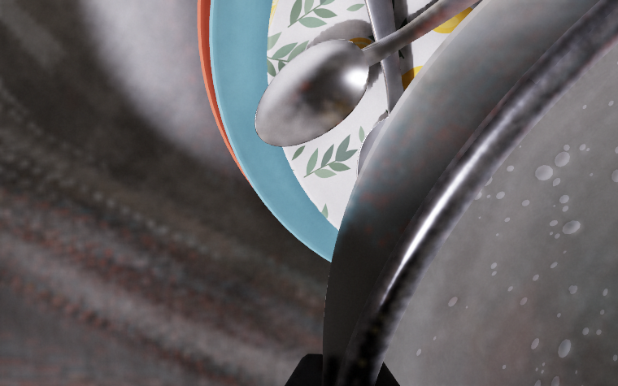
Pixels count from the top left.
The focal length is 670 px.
Input: depth check: the spoon at column 303, row 87 beyond the point at column 415, row 379? Answer yes or no.
Output: Yes
Input: Need to know the nearer one: the point at column 273, row 373 or the point at column 247, row 56.
Output: The point at column 247, row 56
Input: Range to the point at column 424, row 323, in mm?
Output: 148 millimeters
Input: How far from the camera would you say the point at column 334, row 201 is, in mm?
Output: 261 millimeters
Input: Compute the depth of the point at column 88, row 305 in camera coordinates. Report lengths in mm.
Output: 262 millimeters
Input: Need depth of the point at column 122, row 57 from the camera. Report lengths in mm.
Output: 258 millimeters
Input: need distance the spoon at column 303, row 87 to the point at column 424, row 323
Report lengths in mm.
Output: 108 millimeters
